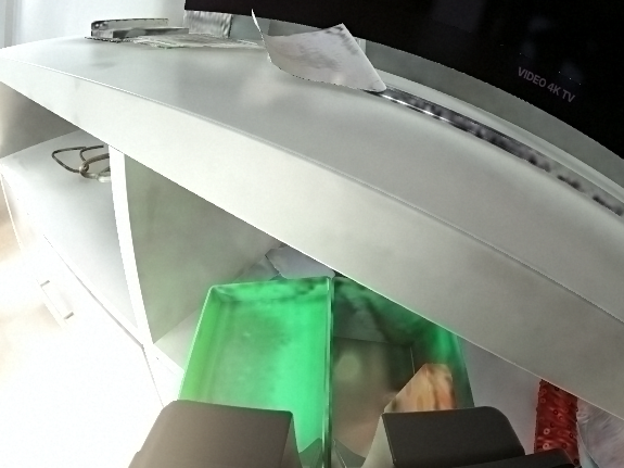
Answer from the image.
hand-frame displacement to the thin curved sheet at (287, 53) (centimeters) ... left 4 / up 21 / forward 19
sideways offset of the drawer at (98, 319) from fingertips (centimeters) ... left 26
estimated depth of the drawer at (98, 319) (centimeters) ... 31
